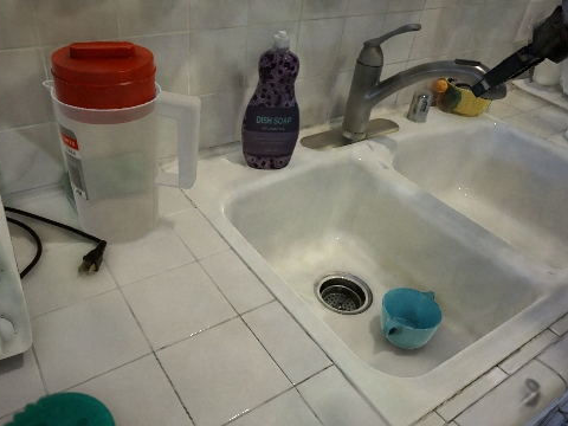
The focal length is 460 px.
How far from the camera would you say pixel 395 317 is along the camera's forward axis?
2.844 ft

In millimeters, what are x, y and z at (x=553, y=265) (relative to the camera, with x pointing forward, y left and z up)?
(1062, -585, -115)

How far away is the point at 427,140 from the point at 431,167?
0.094 meters

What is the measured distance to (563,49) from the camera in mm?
724

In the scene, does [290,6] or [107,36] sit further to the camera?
[290,6]

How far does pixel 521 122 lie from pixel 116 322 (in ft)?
3.526

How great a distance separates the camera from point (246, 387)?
48.6 cm

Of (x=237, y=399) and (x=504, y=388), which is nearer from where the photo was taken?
(x=237, y=399)

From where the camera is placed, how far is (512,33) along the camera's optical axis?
1272mm

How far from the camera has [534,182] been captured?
44.23 inches

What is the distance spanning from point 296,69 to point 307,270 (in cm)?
40.0

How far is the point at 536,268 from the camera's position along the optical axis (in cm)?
75.6

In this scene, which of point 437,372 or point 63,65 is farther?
point 437,372

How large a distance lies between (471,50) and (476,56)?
34 millimetres

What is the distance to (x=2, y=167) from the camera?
0.645 metres

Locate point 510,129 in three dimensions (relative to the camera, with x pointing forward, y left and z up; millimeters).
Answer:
(1145, -534, 198)

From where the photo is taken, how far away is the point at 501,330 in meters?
0.609
